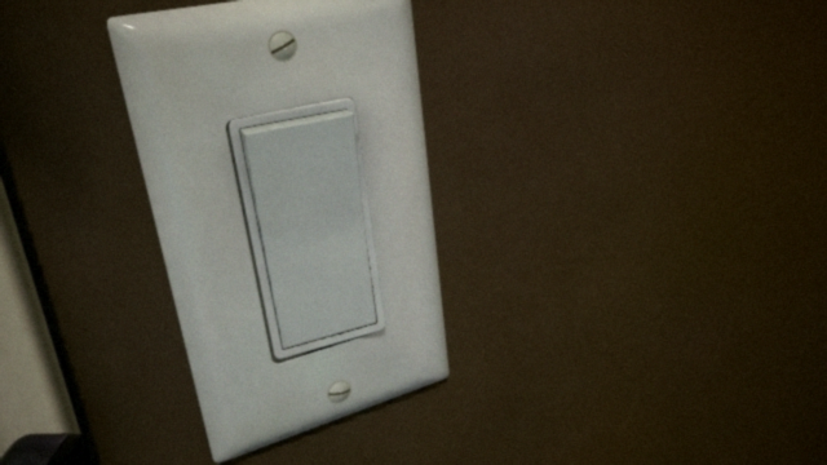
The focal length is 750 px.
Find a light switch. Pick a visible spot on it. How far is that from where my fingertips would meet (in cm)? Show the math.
Where the fingertips would meet: pixel (468, 426), depth ≈ 9.9 cm
Light switch: pixel (283, 171), depth ≈ 18.2 cm
Ahead = object depth - fingertip depth = 18.2 - 9.9 = 8.3 cm
Right of the fingertips ≈ -3.9 cm
Down from the fingertips ≈ -4.1 cm
Straight-line distance = sqrt(ahead^2 + right^2 + down^2) = sqrt(8.3^2 + (-3.9)^2 + (-4.1)^2) = 10.0 cm
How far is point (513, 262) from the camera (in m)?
0.236
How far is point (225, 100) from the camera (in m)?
0.176
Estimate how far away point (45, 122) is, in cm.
16.5
